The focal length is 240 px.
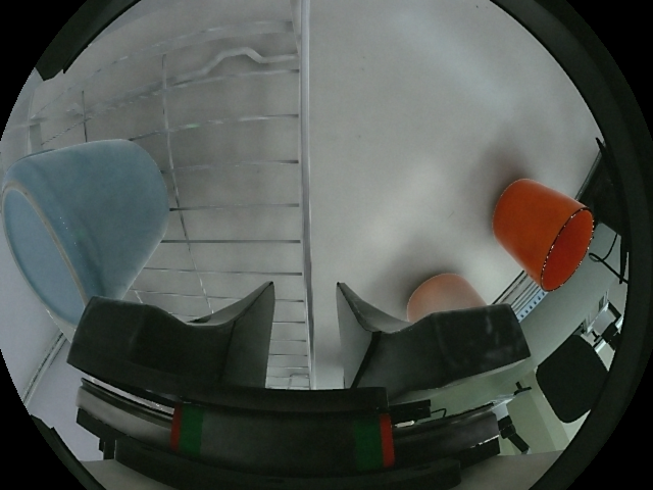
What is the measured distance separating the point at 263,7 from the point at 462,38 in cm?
16.1

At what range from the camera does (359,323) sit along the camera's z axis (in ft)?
0.256

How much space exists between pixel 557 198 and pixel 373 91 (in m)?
0.179

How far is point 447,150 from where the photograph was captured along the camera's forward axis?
0.566ft

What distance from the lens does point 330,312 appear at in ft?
0.849

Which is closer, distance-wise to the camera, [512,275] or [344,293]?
[344,293]

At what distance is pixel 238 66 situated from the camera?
0.431ft

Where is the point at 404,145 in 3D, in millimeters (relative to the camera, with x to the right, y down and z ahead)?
(62, -80, 170)

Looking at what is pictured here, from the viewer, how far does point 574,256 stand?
14.6 cm

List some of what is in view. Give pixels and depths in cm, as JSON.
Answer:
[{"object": "orange cup", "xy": [537, 239], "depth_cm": 13.8}, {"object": "blue cup", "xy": [62, 209], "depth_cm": 4.7}, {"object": "white dish rack", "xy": [299, 11], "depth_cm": 6.1}]

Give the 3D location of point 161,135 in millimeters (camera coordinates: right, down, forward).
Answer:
(-139, -92, 150)

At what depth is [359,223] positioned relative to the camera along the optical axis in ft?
0.669

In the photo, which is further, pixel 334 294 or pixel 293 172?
pixel 334 294

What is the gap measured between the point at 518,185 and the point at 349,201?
0.566ft

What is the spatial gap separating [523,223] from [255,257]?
249 mm

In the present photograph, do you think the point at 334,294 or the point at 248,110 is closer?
the point at 248,110

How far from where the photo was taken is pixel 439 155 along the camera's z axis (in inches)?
6.88

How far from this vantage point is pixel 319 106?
0.153 metres
